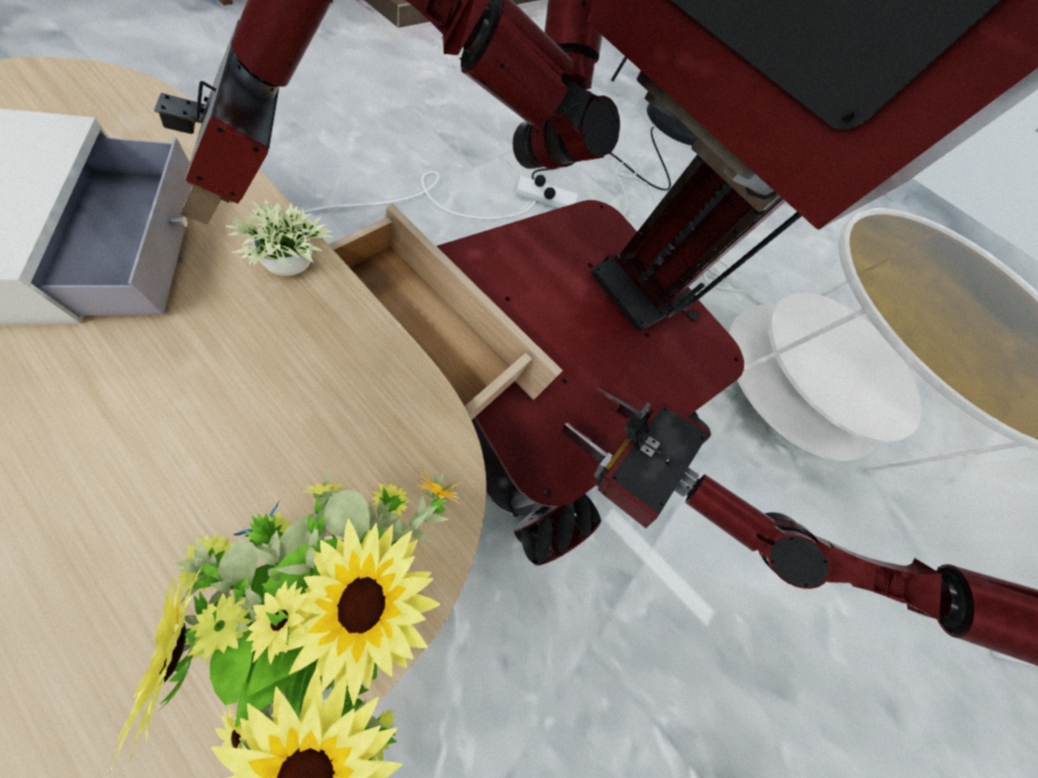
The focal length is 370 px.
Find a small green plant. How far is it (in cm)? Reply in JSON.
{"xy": [282, 256], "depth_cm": 46.6}
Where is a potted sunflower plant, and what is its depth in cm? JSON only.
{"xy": [313, 654], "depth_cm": 22.5}
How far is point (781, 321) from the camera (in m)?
1.07
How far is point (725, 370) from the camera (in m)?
0.77
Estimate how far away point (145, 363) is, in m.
0.41
